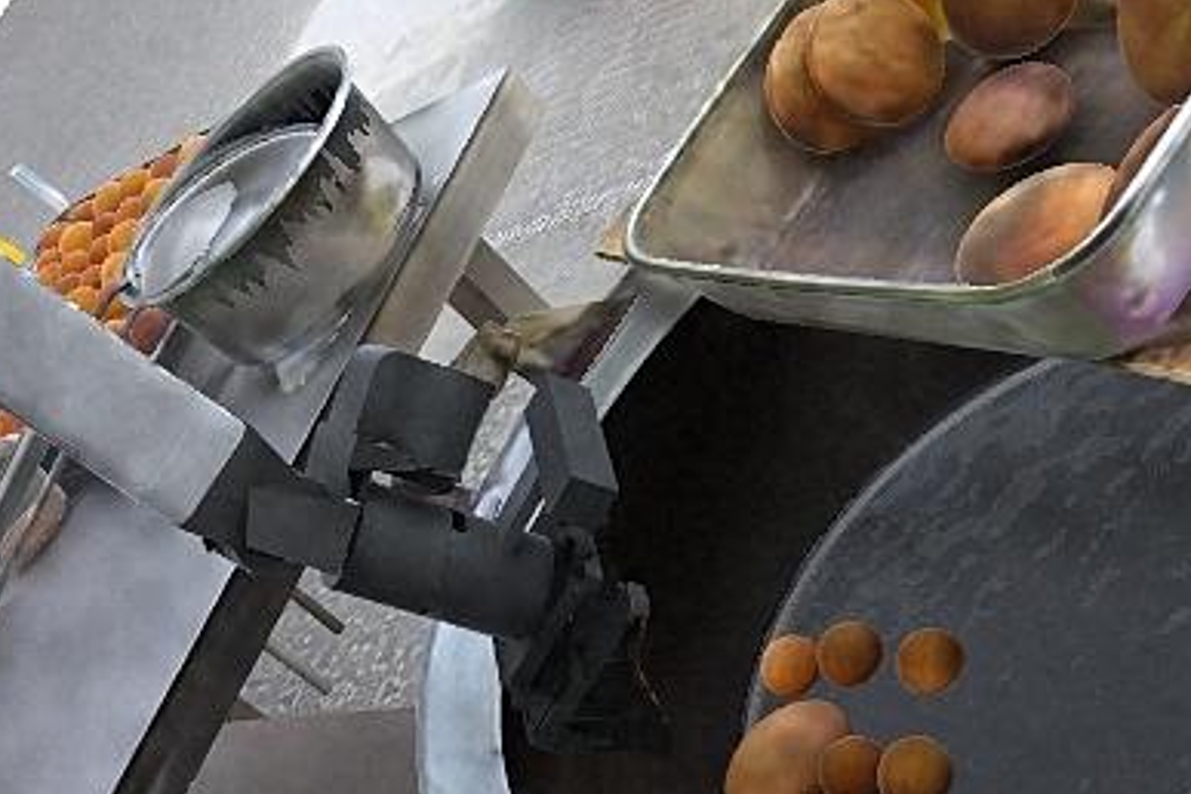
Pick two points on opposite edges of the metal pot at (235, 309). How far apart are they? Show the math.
Real size ≈ 17.7 cm
Edge pixels: (178, 321), (382, 117)
Size in the image = sqrt((382 - 178)^2 + (321 - 117)^2) = 288 px
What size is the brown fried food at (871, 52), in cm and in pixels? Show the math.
Real size ≈ 7.7 cm
Edge pixels: (822, 3), (926, 107)
Size in the image = sqrt((926 - 822)^2 + (107 - 3)^2) = 147 px
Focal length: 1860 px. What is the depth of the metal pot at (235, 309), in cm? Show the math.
Distance = focal length * real size / size in the image = 1860 * 17.7 / 288 = 114.3 cm
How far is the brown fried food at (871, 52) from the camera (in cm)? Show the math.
Distance = focal length * real size / size in the image = 1860 * 7.7 / 147 = 97.4 cm
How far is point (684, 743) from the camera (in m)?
1.091
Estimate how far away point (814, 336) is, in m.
1.143
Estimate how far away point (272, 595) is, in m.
1.059
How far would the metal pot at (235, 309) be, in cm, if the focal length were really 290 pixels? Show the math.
Distance = focal length * real size / size in the image = 290 * 17.7 / 288 = 17.8 cm
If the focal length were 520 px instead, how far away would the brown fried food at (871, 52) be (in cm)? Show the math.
Distance = focal length * real size / size in the image = 520 * 7.7 / 147 = 27.2 cm
